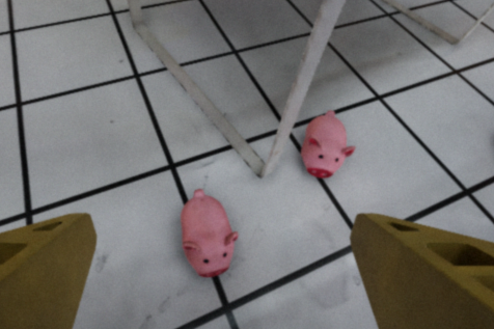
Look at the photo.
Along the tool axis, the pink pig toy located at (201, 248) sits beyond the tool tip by 40 millimetres.
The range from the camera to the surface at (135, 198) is 198 millimetres.
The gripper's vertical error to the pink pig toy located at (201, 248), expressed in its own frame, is 59 millimetres down.
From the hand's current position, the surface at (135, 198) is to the left.
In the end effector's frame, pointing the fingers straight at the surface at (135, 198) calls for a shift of 58 millimetres left and 61 millimetres down.
